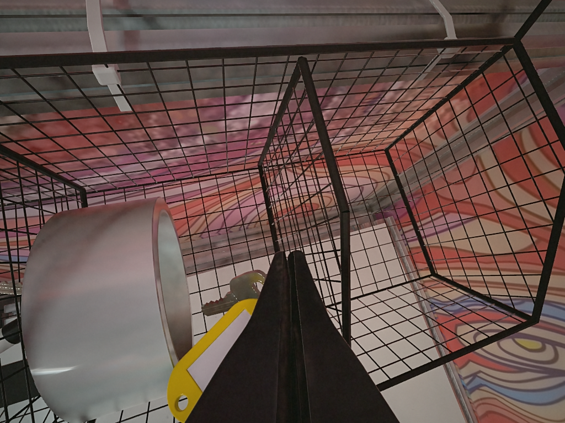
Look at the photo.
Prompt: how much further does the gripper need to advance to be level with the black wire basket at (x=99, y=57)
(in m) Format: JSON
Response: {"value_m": 0.033}

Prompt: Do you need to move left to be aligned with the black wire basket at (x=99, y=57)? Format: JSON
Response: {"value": true}

